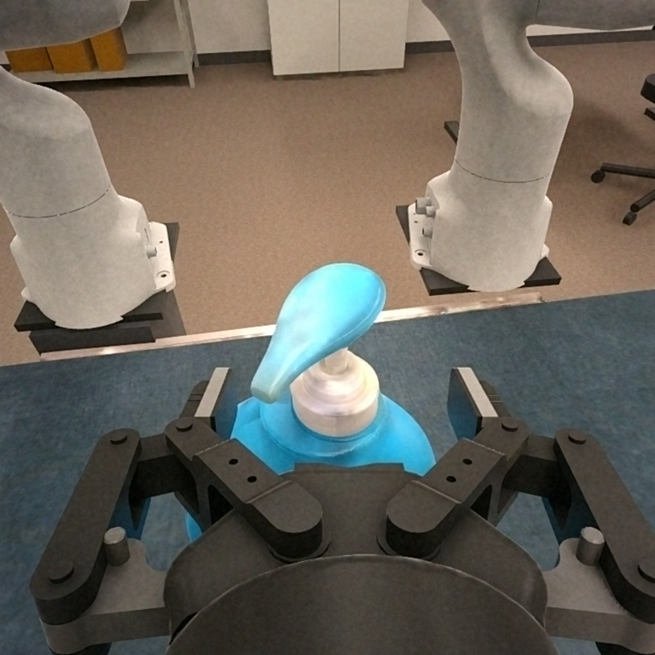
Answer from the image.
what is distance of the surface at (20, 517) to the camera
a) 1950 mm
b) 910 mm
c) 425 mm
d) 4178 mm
c
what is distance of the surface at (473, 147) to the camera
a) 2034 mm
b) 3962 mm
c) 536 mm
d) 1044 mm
c
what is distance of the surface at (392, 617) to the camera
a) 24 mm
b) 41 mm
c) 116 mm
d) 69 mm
d
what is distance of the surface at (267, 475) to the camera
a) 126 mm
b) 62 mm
a
